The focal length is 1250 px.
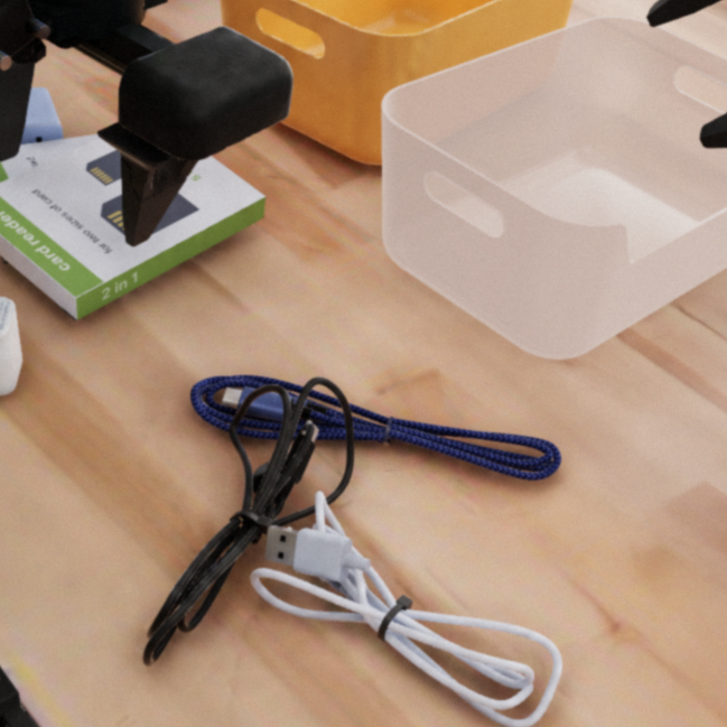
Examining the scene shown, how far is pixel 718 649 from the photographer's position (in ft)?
1.459

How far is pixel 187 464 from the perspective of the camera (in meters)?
0.499

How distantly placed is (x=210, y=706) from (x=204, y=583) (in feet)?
0.134

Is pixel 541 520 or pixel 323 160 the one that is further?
pixel 323 160

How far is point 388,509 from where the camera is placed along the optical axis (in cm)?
48.8

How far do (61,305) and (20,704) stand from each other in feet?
0.671

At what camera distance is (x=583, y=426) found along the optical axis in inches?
21.09

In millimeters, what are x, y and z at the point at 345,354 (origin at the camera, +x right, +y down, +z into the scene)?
(-8, -4, 561)

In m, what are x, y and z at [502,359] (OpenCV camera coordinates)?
(0.063, -0.002, 0.568)

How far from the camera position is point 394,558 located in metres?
0.468

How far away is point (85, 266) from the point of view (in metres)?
0.561

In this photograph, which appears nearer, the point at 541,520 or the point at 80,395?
the point at 541,520

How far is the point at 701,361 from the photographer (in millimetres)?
578

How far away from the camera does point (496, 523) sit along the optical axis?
1.595 feet

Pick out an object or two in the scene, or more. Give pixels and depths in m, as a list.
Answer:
- black bundled cord (273, 484): 0.458 m
- translucent plastic bin (533, 233): 0.519 m
- white bundled cord (319, 549): 0.430 m
- blue bundled cord (364, 431): 0.513 m

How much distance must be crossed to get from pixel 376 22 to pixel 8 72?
0.320 meters

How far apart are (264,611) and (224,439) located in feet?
0.299

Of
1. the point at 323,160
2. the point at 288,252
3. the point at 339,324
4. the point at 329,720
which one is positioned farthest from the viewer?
the point at 323,160
